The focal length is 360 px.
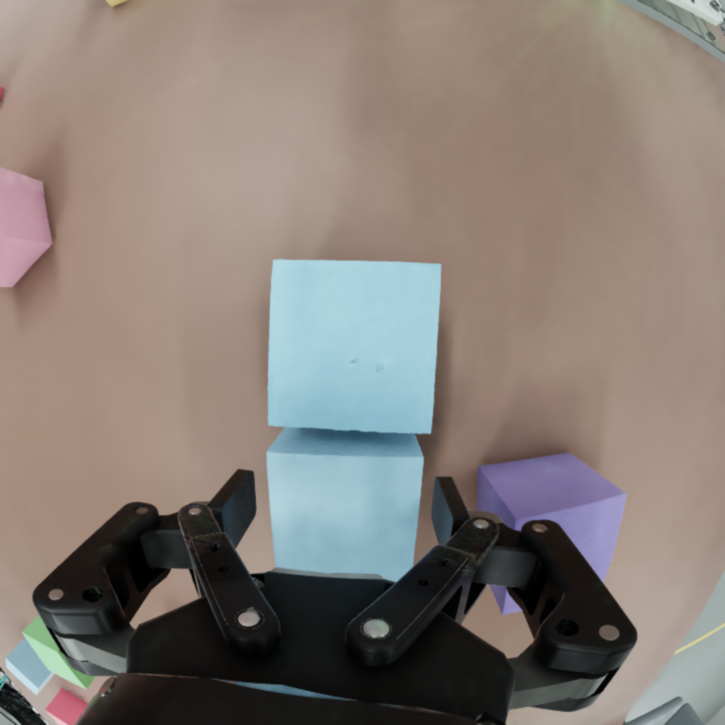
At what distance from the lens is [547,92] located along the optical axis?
161 mm

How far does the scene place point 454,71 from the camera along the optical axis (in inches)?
6.38

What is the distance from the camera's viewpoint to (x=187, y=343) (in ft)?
0.607

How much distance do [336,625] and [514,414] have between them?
154mm

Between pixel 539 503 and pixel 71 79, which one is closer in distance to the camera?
pixel 539 503

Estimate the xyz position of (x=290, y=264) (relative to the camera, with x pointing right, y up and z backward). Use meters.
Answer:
(-0.025, 0.034, -0.121)

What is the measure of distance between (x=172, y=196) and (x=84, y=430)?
0.543 ft

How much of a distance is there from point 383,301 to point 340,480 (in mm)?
67

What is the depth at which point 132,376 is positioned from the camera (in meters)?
0.188

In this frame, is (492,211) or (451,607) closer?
(451,607)

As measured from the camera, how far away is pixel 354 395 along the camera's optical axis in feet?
0.413

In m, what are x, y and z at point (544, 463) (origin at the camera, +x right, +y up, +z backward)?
(0.102, -0.056, -0.180)

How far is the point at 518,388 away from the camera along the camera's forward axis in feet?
0.606

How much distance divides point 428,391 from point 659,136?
0.261m

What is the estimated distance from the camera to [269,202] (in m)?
0.175

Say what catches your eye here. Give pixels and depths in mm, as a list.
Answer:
- light blue block [378,331]: 123 mm

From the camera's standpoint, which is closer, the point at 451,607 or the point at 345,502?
the point at 451,607

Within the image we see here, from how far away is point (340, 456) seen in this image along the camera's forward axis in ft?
0.422
